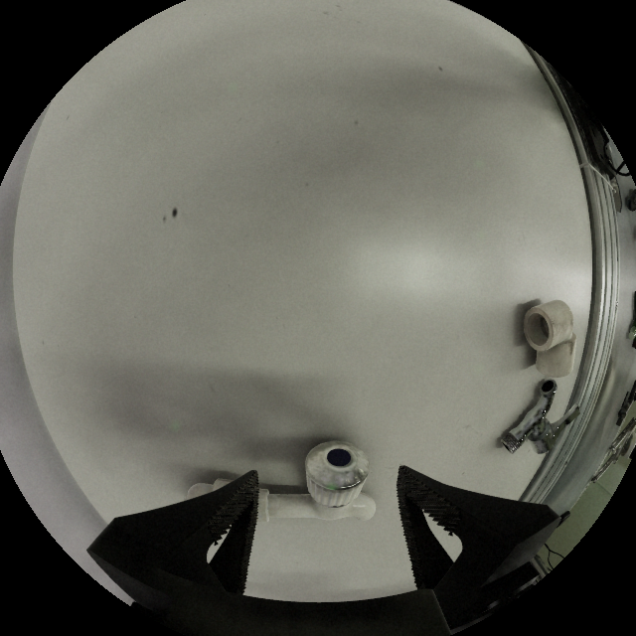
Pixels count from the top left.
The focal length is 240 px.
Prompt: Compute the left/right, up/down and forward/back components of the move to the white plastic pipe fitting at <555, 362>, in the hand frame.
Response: 175 mm right, 44 mm up, 22 mm forward

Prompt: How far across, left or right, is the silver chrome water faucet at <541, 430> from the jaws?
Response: 203 mm right

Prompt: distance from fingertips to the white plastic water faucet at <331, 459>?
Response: ~30 mm

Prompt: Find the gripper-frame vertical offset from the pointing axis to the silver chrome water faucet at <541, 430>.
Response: 29 mm down

